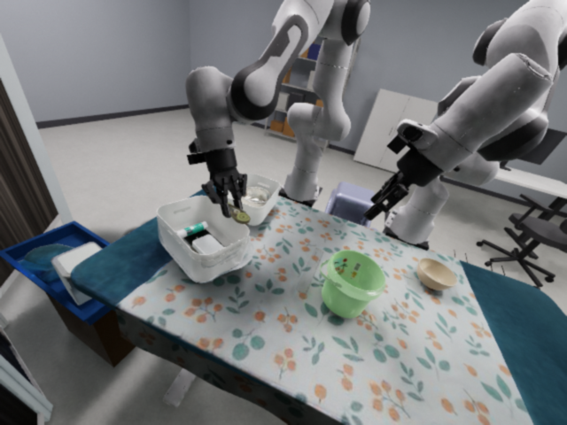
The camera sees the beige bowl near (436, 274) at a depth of 77.9 cm.
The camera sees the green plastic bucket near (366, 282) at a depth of 63.3 cm.
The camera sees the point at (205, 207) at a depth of 73.4 cm.
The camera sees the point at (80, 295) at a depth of 80.4 cm.
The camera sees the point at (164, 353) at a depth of 51.7 cm.
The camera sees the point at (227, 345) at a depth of 47.5 cm.
